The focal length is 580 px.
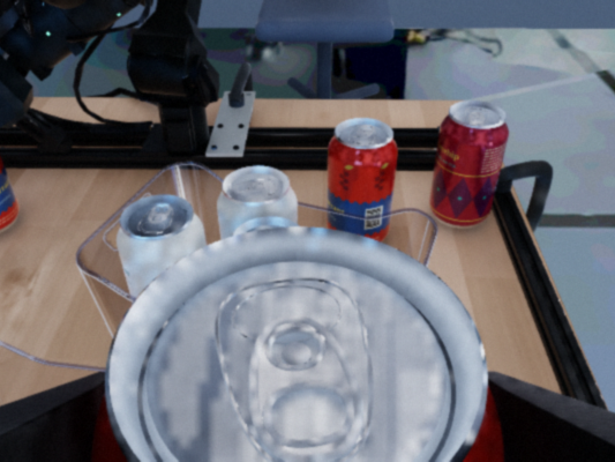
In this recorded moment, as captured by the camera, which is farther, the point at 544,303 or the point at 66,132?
the point at 66,132

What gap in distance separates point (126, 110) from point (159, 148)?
17.6cm

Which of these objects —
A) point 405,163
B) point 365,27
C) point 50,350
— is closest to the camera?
point 50,350

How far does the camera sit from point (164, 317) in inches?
3.77

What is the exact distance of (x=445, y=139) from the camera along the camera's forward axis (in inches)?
22.34

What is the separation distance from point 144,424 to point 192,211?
1.186ft

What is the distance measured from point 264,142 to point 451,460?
2.301 ft

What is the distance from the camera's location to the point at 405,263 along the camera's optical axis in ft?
0.32

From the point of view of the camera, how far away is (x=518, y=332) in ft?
1.67

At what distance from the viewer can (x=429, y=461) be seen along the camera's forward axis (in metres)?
0.08

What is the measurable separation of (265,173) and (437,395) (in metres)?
0.41

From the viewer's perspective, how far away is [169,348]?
0.09 m

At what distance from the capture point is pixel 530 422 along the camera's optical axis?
0.09m

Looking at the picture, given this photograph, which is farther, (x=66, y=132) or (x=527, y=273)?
(x=66, y=132)

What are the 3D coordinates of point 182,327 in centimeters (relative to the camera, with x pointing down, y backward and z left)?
(1.5, -9.2, 2.0)

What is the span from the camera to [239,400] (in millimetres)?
81

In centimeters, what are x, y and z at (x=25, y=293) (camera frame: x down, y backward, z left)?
(6.0, -54.7, 26.7)
